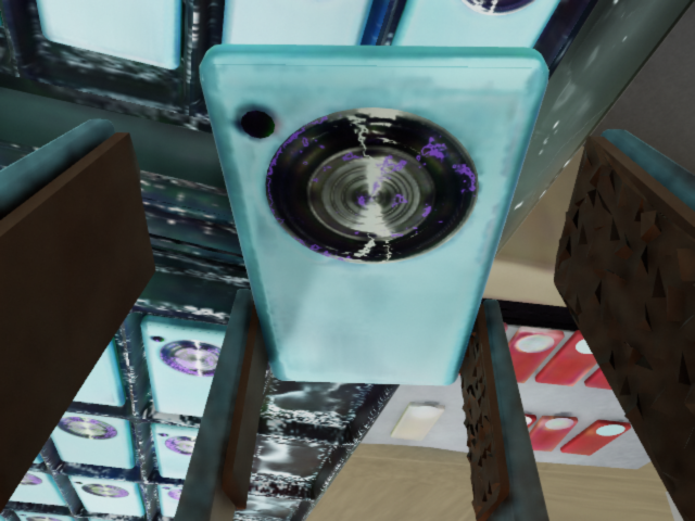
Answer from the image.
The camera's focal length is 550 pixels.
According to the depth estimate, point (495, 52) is 84 millimetres from the camera.
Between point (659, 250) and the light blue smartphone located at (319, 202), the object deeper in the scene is the light blue smartphone located at (319, 202).
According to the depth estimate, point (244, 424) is 127 millimetres from the camera.
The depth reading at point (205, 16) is 219 millimetres.
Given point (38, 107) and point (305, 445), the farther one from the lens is point (305, 445).
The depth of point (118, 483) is 461 millimetres.
